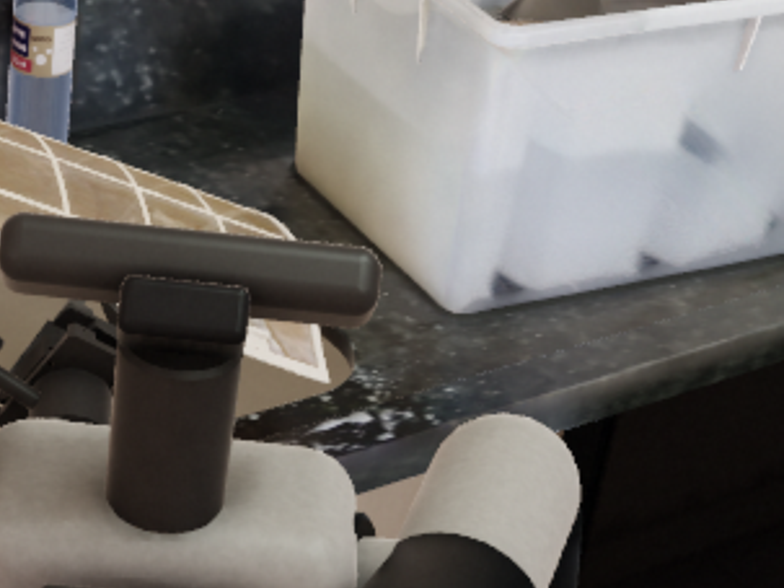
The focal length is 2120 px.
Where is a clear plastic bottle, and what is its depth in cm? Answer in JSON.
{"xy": [55, 14], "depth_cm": 191.8}
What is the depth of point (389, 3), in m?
1.825
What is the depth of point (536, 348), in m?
1.818
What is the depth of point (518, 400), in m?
1.706
